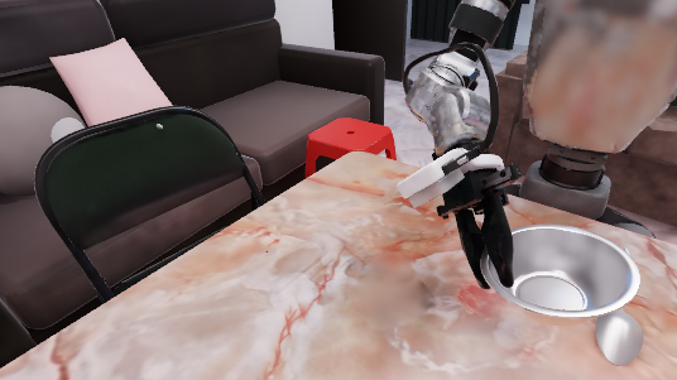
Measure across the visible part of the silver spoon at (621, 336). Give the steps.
Actual size: about 4.8 cm
Opposite edges: (598, 345), (641, 330)
Size in pixels = sqrt((641 - 598)^2 + (345 - 330)^2) = 46 px
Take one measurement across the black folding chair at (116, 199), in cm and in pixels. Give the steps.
Actual size: about 43.1 cm
Opposite edges: (58, 236), (226, 131)
Size in pixels = sqrt((226 - 58)^2 + (236 - 131)^2) = 198 px
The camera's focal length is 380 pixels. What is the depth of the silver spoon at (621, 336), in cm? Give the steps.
Distance from the camera = focal length * actual size / size in pixels = 380 * 4.8 / 46 = 39.7 cm
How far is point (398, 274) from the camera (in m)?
0.47
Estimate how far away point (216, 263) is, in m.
0.48
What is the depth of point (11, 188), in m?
1.22
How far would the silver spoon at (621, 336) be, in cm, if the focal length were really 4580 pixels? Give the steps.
Distance from the camera = focal length * actual size / size in pixels = 4580 * 4.8 / 46 = 477.9 cm
